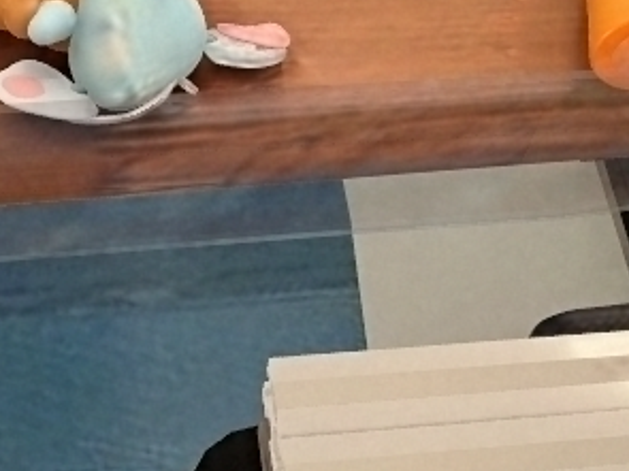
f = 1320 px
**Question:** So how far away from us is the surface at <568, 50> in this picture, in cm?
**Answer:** 38.6

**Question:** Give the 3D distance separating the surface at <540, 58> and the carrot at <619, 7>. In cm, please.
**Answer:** 3.0

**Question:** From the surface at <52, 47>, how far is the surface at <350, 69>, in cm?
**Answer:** 8.3

